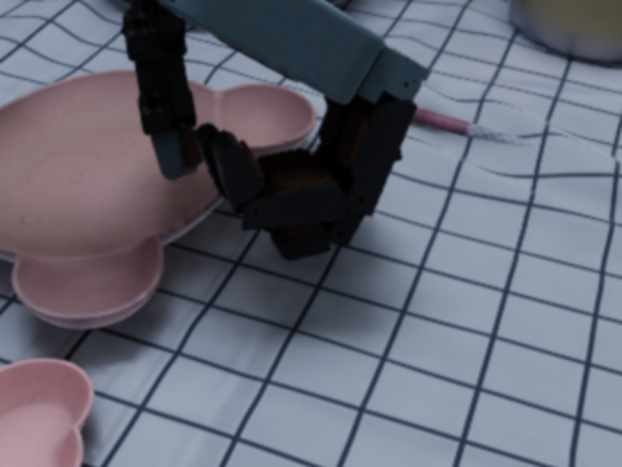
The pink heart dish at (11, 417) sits 15 inches from the camera.
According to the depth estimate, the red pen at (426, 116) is 23 inches from the camera.
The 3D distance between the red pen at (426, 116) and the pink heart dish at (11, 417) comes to 13 inches.
